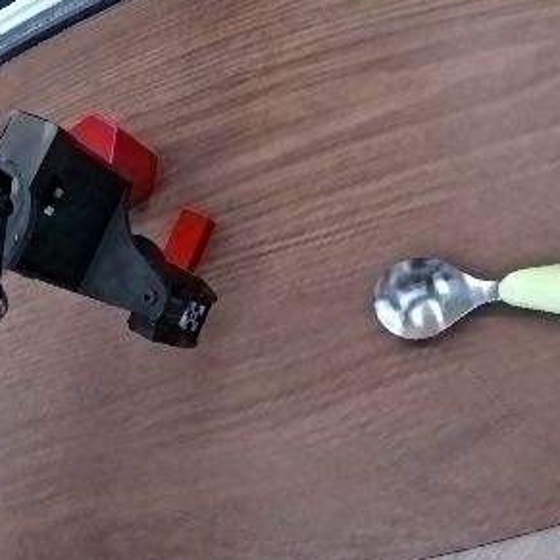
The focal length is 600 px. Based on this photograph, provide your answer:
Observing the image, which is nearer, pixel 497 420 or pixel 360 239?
pixel 497 420

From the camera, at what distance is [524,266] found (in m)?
0.239

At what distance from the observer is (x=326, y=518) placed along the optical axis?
0.812ft

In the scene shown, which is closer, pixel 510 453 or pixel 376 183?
pixel 510 453

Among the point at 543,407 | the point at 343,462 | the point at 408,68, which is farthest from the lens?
the point at 408,68

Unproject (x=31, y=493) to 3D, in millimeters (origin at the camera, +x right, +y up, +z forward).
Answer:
(-142, -115, 302)

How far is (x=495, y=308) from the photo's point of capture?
0.786 feet

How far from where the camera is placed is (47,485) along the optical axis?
0.299 m

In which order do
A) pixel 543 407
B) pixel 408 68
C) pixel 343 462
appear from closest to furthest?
pixel 543 407 → pixel 343 462 → pixel 408 68

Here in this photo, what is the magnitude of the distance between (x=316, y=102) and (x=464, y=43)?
7.9 centimetres

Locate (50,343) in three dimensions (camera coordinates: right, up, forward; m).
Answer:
(-0.126, -0.034, 0.313)

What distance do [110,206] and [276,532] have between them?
15.5cm

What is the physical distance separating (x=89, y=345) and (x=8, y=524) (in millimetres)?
120

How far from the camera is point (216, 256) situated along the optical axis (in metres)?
0.287

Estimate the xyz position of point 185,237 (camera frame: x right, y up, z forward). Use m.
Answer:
(-0.045, 0.020, 0.284)

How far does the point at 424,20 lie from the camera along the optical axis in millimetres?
276

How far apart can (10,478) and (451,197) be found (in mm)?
280

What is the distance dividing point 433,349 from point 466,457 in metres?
0.048

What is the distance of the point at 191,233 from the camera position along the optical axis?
283mm

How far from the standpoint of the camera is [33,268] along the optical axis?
0.611 feet

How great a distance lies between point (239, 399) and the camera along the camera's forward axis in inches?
10.65

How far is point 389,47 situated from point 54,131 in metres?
0.176
